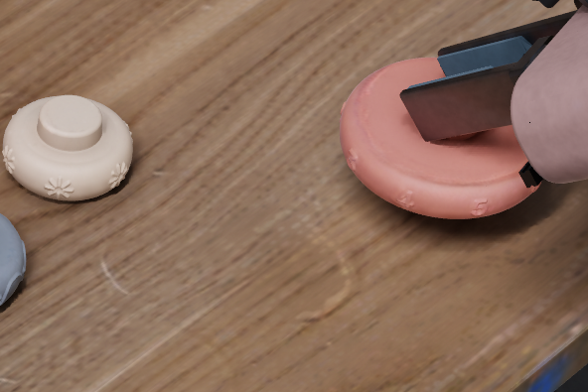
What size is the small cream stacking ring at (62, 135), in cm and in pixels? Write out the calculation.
Actual span ≈ 5.0 cm
Edges: (3, 147), (132, 147)
Apparent span = 132 - 3 = 129 px
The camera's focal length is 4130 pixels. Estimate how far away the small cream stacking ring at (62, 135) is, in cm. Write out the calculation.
Depth = focal length * actual span / apparent span = 4130 * 5.0 / 129 = 160.1 cm
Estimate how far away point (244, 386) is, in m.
1.543
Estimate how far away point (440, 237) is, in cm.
162.1
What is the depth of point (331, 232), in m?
1.614
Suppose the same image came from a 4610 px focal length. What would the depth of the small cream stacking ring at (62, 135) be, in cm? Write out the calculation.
Depth = focal length * actual span / apparent span = 4610 * 5.0 / 129 = 178.7 cm
